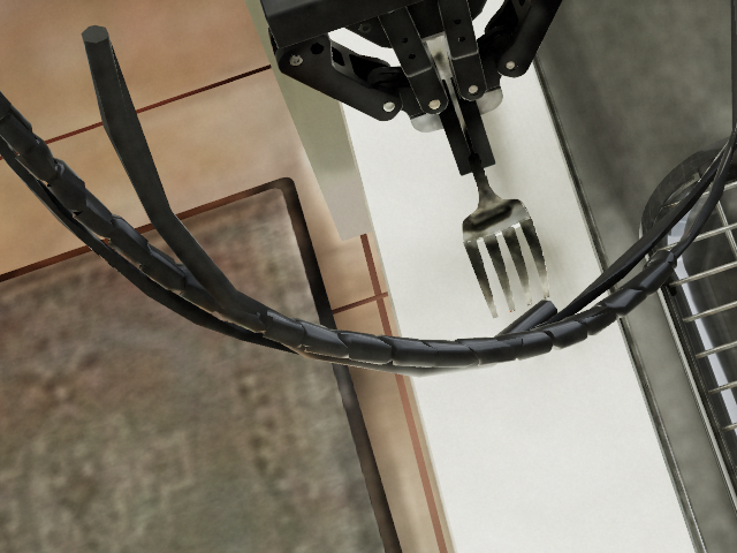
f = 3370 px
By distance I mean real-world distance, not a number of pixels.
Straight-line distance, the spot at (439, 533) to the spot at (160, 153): 2 feet.
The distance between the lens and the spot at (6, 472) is 9 feet.
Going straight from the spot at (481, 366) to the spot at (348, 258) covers 6 feet.
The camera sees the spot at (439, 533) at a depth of 9 feet.
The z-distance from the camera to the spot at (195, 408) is 9 feet.
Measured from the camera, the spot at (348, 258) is 9 feet away.
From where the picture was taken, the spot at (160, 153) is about 10 feet away.
